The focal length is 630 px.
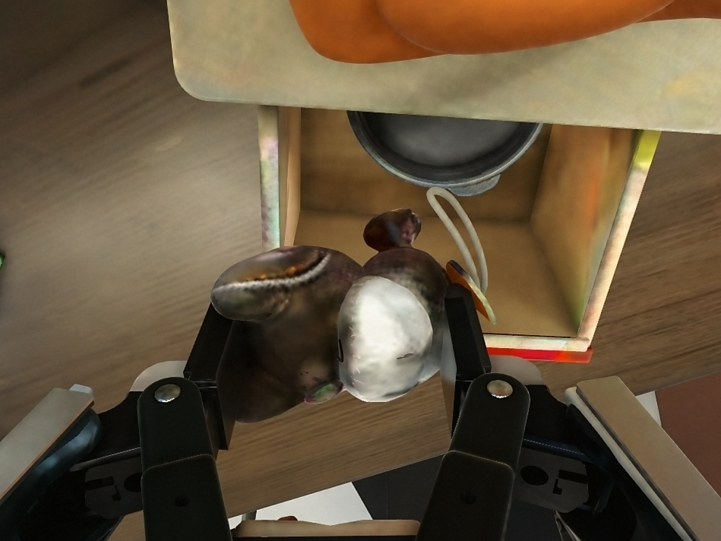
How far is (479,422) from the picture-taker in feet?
0.381

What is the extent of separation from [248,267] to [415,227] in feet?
0.145

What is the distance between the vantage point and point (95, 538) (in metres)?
0.126

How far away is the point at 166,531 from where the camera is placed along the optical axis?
9.3cm

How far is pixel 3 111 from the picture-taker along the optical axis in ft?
0.903

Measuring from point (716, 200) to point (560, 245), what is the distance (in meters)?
0.106

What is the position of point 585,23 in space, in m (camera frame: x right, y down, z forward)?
(0.032, -0.035, 0.090)

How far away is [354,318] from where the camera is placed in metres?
0.143

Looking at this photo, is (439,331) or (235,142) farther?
(235,142)

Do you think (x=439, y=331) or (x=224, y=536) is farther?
(x=439, y=331)

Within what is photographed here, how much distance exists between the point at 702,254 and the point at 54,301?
329 mm

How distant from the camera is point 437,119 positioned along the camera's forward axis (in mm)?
211

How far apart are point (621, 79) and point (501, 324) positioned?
96mm

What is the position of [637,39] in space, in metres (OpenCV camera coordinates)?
(0.065, -0.054, 0.147)

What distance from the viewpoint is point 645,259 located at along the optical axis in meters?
0.311

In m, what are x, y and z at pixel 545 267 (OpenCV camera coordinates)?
(0.075, -0.001, 0.254)

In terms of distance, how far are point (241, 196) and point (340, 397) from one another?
137 millimetres

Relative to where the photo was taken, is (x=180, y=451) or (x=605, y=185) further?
(x=605, y=185)

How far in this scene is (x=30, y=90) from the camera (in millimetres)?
270

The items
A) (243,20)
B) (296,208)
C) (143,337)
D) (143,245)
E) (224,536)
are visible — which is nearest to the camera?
(224,536)

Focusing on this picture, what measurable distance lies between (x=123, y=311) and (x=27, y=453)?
9.26 inches

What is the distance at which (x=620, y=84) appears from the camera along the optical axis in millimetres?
153

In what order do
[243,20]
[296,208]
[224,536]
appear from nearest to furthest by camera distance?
[224,536] → [243,20] → [296,208]
